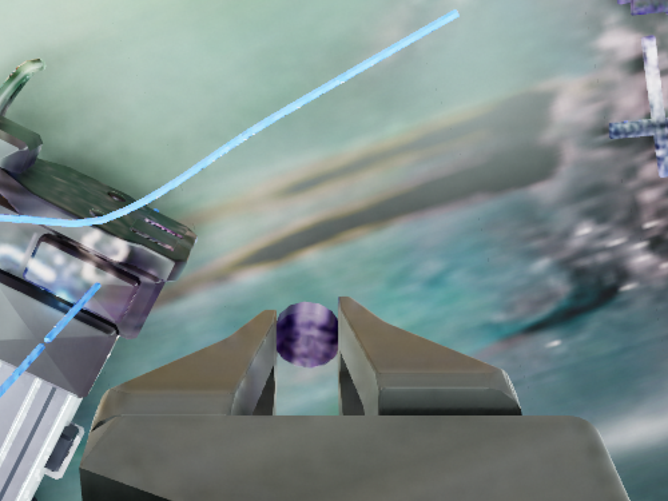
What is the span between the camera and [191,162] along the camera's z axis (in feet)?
1.040

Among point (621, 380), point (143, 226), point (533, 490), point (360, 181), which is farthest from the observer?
point (621, 380)

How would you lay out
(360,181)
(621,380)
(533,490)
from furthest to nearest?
(621,380)
(360,181)
(533,490)

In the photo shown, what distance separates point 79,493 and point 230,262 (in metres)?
0.114

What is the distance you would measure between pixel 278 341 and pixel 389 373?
7.6 centimetres

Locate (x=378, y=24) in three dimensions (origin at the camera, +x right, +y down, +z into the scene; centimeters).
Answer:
(1.5, -7.6, 30.5)

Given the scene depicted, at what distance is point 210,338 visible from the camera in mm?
336

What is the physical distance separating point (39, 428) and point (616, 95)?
22.6 centimetres

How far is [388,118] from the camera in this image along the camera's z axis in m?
0.314

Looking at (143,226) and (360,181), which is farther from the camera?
(360,181)

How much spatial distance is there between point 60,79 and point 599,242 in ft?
0.654

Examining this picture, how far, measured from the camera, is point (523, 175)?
0.321 m

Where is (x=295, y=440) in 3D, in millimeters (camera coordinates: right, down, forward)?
(-5, 25, 120)

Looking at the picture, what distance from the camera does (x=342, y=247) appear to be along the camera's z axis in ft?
1.074

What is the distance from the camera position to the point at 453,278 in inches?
13.07

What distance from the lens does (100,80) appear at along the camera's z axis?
0.308m

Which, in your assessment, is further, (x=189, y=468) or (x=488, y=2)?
(x=488, y=2)

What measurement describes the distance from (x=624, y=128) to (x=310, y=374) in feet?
0.472

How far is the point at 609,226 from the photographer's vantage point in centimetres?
32.8

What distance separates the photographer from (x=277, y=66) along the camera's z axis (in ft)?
1.012

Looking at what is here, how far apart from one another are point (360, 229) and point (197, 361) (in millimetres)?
183

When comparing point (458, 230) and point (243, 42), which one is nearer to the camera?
point (243, 42)

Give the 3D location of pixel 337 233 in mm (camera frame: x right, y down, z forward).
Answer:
(1, -6, 326)
